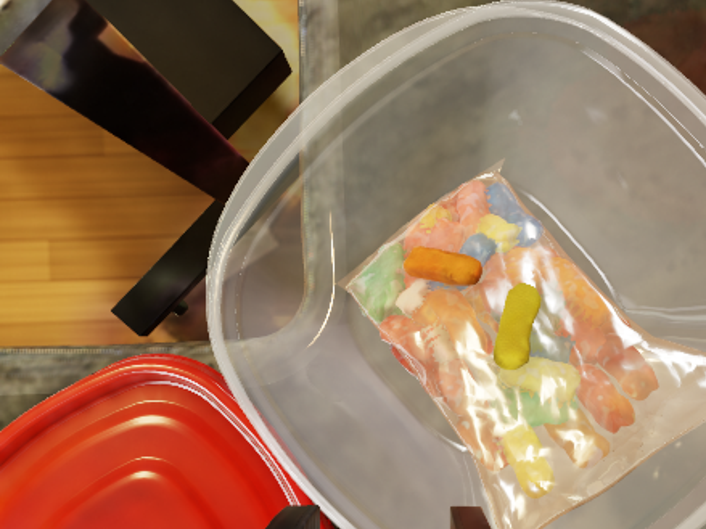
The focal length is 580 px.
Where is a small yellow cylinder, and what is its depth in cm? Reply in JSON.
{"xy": [508, 335], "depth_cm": 19.6}
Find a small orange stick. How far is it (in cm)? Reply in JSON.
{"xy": [418, 264], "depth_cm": 21.1}
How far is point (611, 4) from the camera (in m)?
0.247
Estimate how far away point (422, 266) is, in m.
0.210
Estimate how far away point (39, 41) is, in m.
0.421
